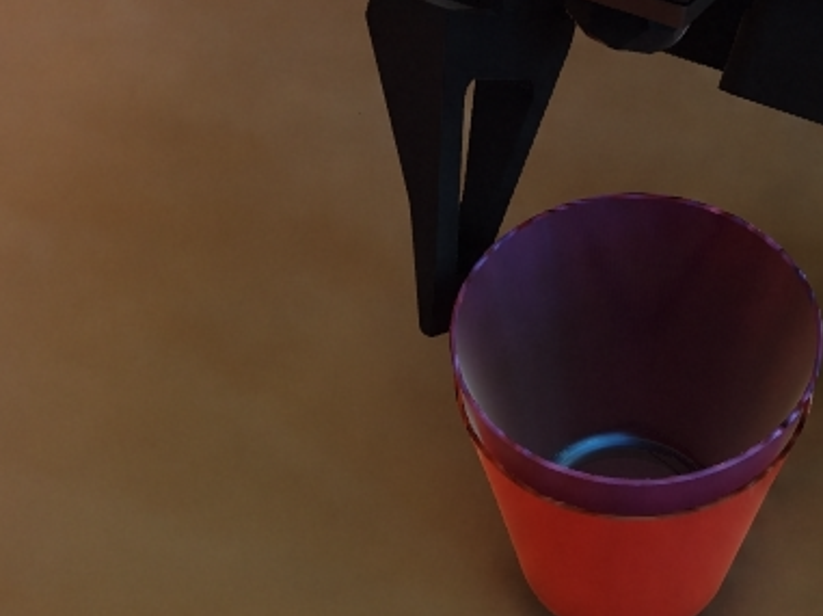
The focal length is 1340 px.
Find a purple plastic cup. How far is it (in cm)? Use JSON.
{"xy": [633, 290], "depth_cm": 32.5}
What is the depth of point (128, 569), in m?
0.378
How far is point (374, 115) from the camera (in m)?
0.468
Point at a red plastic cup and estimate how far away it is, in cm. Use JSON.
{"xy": [631, 573], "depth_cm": 30.5}
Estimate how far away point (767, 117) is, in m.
0.450
